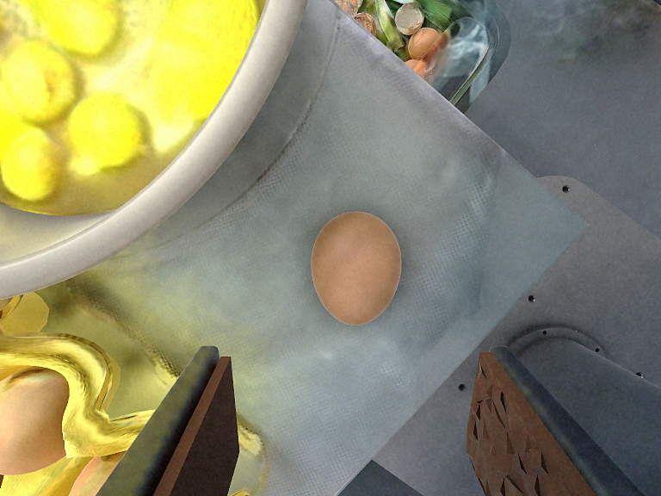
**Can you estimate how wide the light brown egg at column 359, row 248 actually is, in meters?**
approximately 0.039 meters

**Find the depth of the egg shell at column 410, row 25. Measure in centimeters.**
approximately 54.9 centimeters

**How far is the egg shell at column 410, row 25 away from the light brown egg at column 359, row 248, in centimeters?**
approximately 52.6 centimeters

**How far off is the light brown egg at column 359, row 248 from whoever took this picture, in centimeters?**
approximately 15.2 centimeters

